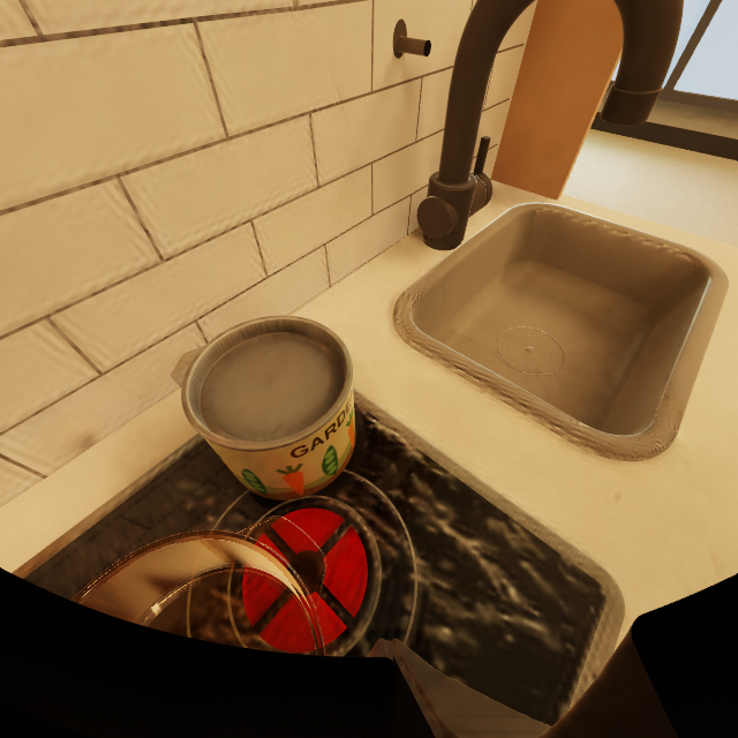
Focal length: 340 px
From the camera, how far is point <149, 105>?

~12.5cm

depth from camera for the tap lever located at <482, 151>

~27.3cm

Estimate the distance from the camera to point <610, 490>.

~16.4cm

Does point <564, 596> or point <200, 238> sit farther from the camera?

point <200, 238>

Could you estimate how far point <263, 185> is from the camera?

~17.6cm

